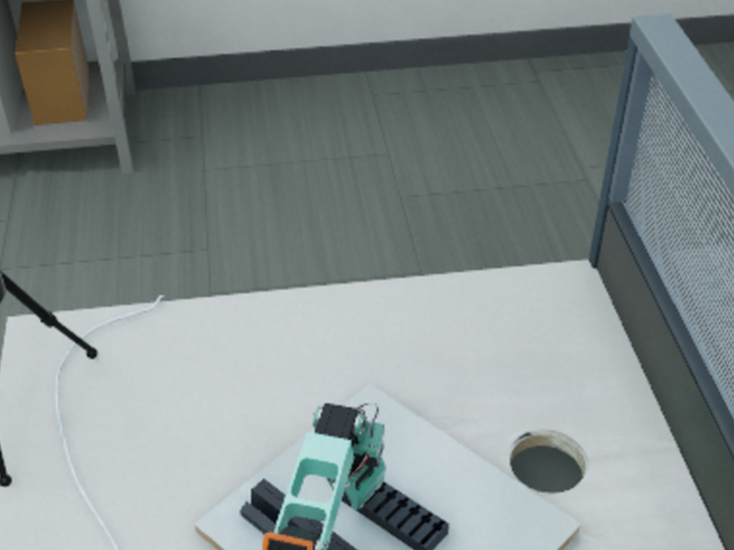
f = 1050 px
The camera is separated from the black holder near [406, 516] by 3.4 ft.
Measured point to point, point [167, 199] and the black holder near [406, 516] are 6.1 ft apart.
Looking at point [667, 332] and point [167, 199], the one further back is point [167, 199].
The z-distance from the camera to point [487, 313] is 4.3 ft.
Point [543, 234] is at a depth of 8.6 ft.
